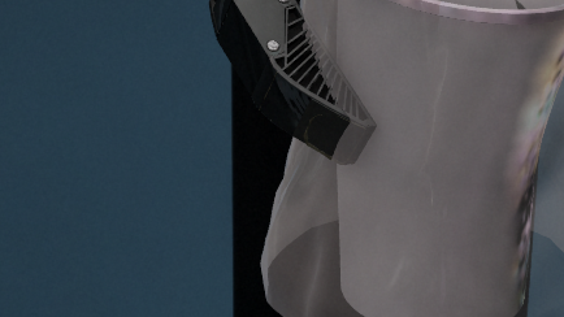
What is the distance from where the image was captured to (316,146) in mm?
856

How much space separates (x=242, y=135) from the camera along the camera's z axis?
147.3 cm

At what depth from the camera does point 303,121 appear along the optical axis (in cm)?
84.9

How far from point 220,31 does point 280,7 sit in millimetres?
27

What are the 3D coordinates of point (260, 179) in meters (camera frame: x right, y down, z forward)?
(-0.014, 0.014, 1.481)

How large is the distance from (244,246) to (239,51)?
66.2cm

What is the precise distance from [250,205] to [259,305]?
0.256 feet

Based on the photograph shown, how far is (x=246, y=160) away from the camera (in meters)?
1.481

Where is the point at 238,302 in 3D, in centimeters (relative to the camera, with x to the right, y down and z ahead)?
(-3.0, 9.8, 154.4)

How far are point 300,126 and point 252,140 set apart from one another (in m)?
0.618

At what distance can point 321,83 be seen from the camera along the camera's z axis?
2.768ft

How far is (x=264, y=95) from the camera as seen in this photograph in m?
0.854

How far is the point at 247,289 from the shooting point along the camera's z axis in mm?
1532

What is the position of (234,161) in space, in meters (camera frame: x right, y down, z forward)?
(-0.031, 0.002, 1.489)

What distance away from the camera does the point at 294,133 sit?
33.71 inches

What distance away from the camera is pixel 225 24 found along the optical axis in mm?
865

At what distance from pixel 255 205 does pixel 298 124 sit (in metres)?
0.644
